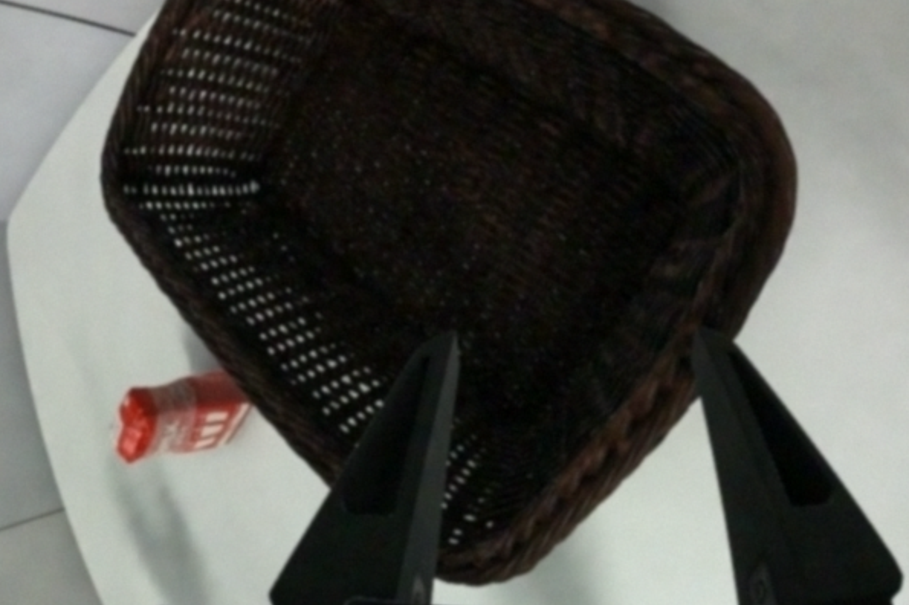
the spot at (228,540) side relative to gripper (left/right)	left
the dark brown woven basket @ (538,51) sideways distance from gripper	left: 8 millimetres
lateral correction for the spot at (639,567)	right: 52 millimetres
